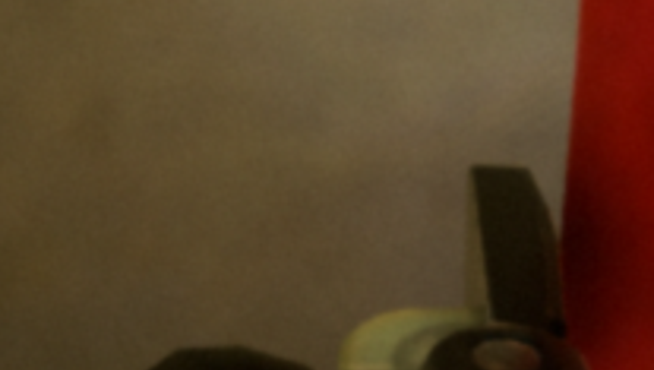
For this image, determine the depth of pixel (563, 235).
16.6 cm

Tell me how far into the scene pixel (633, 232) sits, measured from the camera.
16.1 cm

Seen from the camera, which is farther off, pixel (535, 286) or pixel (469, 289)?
Pixel (469, 289)

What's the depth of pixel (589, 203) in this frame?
16.2 cm

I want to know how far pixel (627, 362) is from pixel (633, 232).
1.4 cm

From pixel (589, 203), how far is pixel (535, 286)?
2.4 cm

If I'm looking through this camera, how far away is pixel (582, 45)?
15.8 cm

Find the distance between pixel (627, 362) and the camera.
16.7 cm

